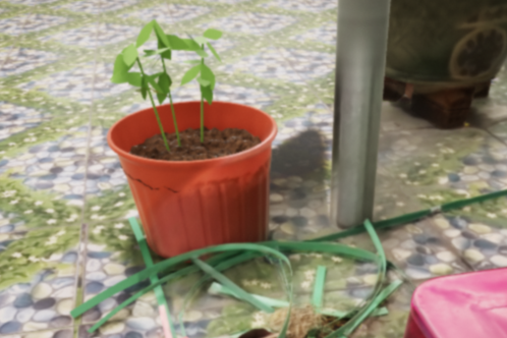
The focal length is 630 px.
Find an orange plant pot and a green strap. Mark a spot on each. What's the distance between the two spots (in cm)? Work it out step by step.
Orange plant pot: pixel (185, 170), depth ~ 117.0 cm
Green strap: pixel (101, 295), depth ~ 122.9 cm
Gap across the image ~ 29.2 cm
Depth gap = 122.9 - 117.0 = 5.9 cm
Straight-line distance = sqrt(gap across the image**2 + depth gap**2) = sqrt(29.2**2 + 5.9**2) = 29.8 cm
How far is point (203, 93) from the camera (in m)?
1.338
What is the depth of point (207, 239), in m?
1.285
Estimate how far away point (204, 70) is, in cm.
133.9
